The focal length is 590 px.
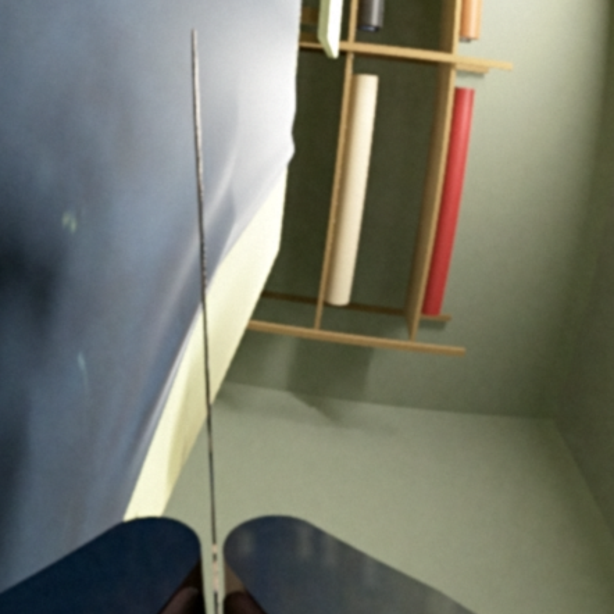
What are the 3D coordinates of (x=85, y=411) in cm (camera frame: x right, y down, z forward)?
(-8.1, 4.2, 20.8)

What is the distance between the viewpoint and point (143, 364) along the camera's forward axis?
272mm

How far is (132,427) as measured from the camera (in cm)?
27.1

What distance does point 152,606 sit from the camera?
9.5 cm

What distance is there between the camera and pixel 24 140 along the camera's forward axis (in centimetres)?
13.0

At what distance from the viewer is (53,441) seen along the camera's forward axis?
0.597 ft

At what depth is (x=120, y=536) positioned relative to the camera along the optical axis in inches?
4.39

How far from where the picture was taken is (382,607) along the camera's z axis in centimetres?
9.7

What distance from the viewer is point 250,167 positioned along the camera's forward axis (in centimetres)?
48.3

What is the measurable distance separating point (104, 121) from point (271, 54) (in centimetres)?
39.3

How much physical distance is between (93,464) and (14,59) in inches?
6.55

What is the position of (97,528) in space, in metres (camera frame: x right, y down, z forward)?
(-0.089, 0.104, 0.244)

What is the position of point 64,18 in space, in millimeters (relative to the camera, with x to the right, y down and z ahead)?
(-65, -77, 135)

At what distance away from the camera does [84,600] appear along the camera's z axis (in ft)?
0.308
